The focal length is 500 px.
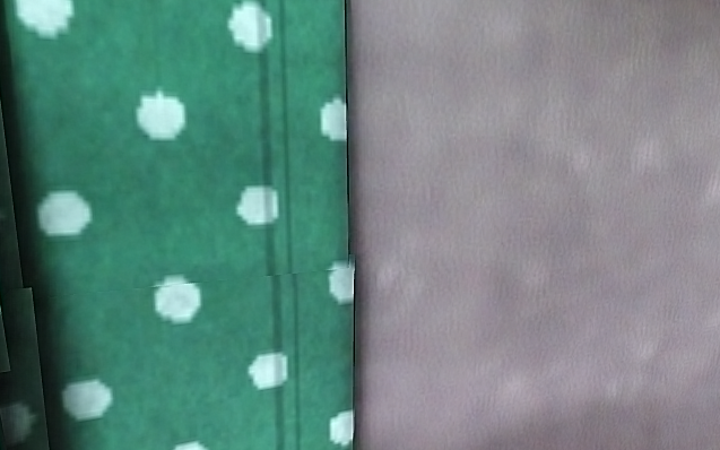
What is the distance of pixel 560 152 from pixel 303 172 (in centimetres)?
7.8

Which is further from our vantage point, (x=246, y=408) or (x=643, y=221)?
(x=643, y=221)

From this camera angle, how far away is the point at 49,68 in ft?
0.28

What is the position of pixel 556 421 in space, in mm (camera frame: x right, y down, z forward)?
(62, 63, 158)

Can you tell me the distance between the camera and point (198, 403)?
0.10 metres

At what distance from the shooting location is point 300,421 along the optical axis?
0.11 metres

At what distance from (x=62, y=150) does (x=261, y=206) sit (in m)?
0.04

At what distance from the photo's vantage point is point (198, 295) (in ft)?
0.33

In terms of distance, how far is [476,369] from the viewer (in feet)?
0.47

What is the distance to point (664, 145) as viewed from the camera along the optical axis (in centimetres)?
15.7

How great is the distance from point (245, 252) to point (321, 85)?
39mm

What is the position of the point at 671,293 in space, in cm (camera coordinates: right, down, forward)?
(10.5, 2.4, 16.9)

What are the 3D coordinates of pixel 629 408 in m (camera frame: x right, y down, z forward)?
(0.092, 0.063, 0.170)

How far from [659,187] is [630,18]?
52 millimetres

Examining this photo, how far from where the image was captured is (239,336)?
0.10m

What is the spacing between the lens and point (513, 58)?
131 millimetres

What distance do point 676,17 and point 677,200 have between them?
0.183 feet

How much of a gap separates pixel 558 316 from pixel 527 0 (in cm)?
9.0

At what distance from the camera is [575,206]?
147 millimetres
